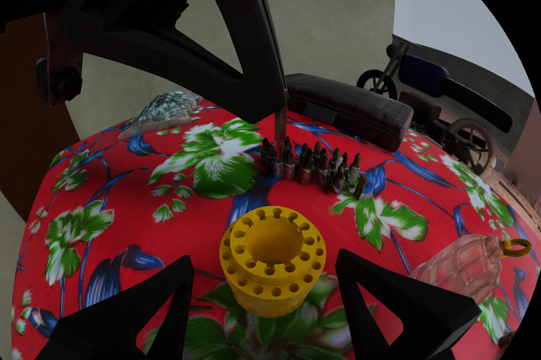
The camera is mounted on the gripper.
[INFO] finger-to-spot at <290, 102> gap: 11.0 inches
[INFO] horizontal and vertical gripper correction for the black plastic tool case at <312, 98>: right 3.3 inches and up 3.7 inches
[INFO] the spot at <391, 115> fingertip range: 9.6 inches
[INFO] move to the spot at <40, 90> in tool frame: left 5.4 inches, up 4.2 inches and forward 0.2 inches
